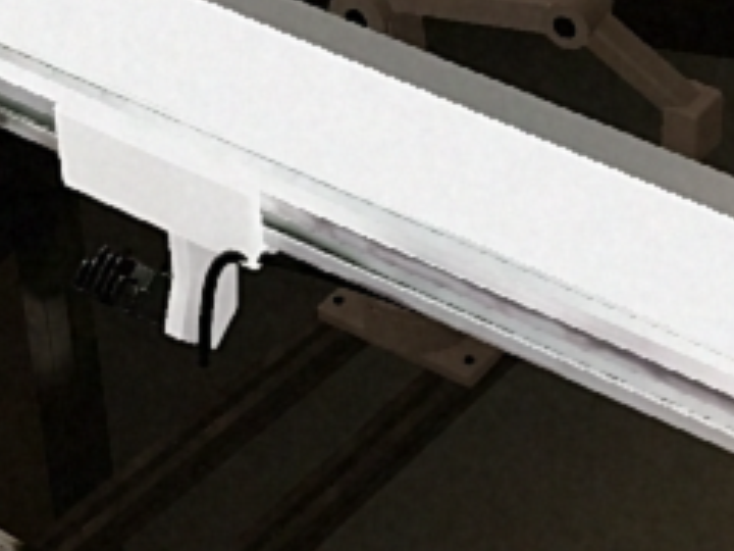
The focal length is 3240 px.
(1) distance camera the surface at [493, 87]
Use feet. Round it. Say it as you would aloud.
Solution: Four feet.
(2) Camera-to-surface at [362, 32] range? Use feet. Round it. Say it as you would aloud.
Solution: Four feet.
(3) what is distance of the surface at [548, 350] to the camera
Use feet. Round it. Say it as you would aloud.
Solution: Four feet.
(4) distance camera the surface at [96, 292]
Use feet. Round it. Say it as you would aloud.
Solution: Five feet.
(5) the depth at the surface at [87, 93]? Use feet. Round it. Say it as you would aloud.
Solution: Five feet.
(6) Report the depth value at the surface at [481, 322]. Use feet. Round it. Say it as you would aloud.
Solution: Four feet.
